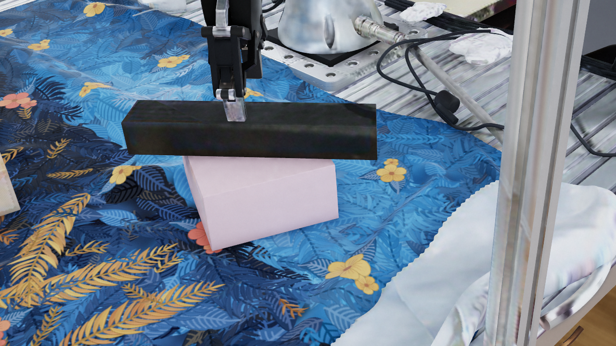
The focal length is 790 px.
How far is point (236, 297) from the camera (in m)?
0.785
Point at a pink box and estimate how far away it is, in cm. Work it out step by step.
Position in the image: (263, 202)
Edge pixels: (195, 204), (334, 167)
Apparent span = sqrt((334 - 195)**2 + (204 - 167)**2) = 144 px
Physical span ~ 15.7 cm
Distance = focal length * physical span / apparent span = 790 * 15.7 / 144 = 86.1 cm
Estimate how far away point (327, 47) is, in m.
1.153
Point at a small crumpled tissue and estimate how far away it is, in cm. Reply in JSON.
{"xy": [417, 13], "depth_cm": 123.6}
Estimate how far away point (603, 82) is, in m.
1.086
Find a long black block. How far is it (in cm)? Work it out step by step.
Position in the image: (333, 129)
Edge pixels: (122, 127), (376, 131)
Apparent span = sqrt((376 - 122)**2 + (131 - 127)**2) = 254 px
Physical span ~ 27.6 cm
Distance = focal length * physical span / apparent span = 790 * 27.6 / 254 = 85.8 cm
